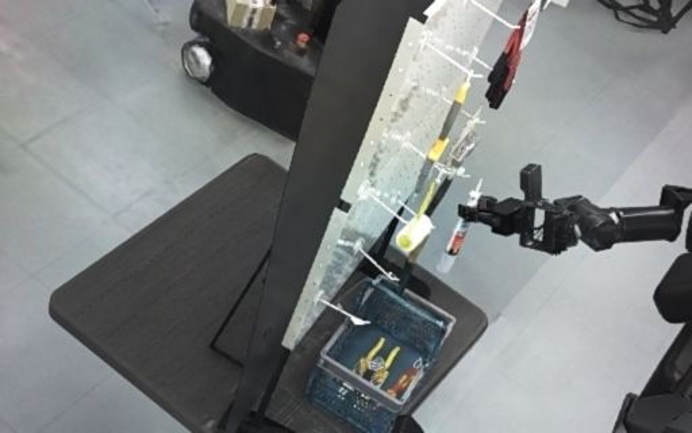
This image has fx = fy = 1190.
Pick the farther one: the yellow handled paint roller @ <406, 244> or the blue basket @ <331, 356>.
a. the yellow handled paint roller
b. the blue basket
b
Which would the camera see as farther away: the point at <308, 33> or the pegboard display @ <377, 110>?
a. the pegboard display @ <377, 110>
b. the point at <308, 33>
b
Can you tell how far the point at <361, 229> is from the camera?
a. 2.24 meters
b. 1.44 meters
a
How far away from the viewer does the point at <387, 106> sit?
a. 2.72 meters
b. 1.85 meters
b
Is the point at <269, 267> more remote from the camera than the point at <656, 225>?
a. No
b. Yes
a
How far is the point at <496, 229> from where the picture was taken?
a. 1.48 meters
b. 2.51 meters
b
How far does the camera sit from the point at <530, 184>?
a. 6.85 meters
b. 2.44 meters
c. 4.09 meters
d. 11.48 meters
b
